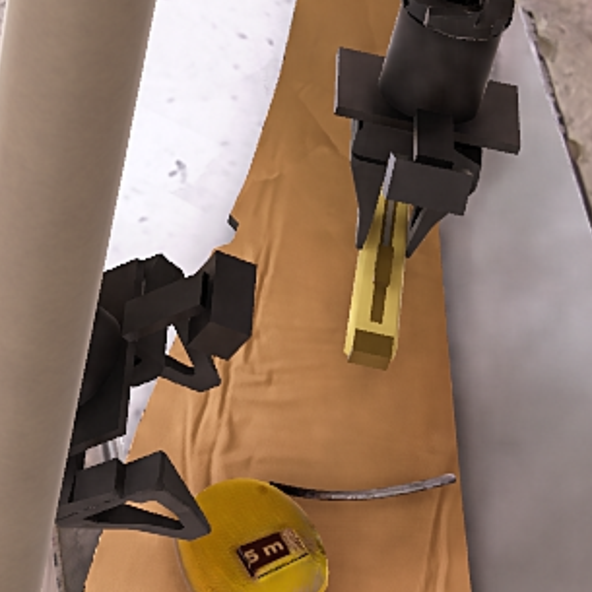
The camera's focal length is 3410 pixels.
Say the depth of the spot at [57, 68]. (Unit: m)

0.94

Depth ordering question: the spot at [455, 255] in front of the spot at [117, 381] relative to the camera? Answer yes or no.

No

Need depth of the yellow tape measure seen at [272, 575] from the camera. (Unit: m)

1.79

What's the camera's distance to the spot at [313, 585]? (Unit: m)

1.79

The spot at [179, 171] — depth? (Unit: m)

1.97

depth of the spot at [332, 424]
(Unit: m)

1.89

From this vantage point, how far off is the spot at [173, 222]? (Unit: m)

1.95

